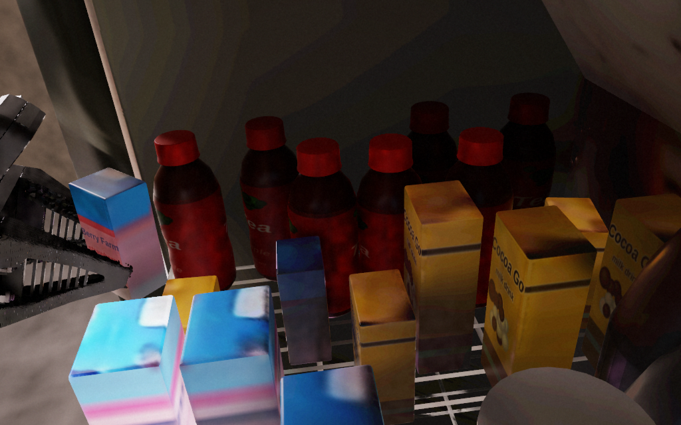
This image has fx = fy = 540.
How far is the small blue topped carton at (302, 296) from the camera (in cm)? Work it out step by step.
Physical span ≈ 8.8 cm
Endpoints: (296, 237), (310, 363)
Span in the image = √((310 − 296)² + (363 − 237)²) = 127 px
Depth = focal length × physical span / span in the image = 540 × 8.8 / 127 = 37.4 cm
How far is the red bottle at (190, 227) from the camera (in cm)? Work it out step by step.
Physical span ≈ 4.9 cm
Endpoints: (162, 233), (226, 221)
Span in the image = √((226 − 162)² + (233 − 221)²) = 65 px
Depth = focal length × physical span / span in the image = 540 × 4.9 / 65 = 40.7 cm
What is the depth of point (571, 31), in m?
0.387
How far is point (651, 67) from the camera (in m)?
0.307
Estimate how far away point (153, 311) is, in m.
0.250
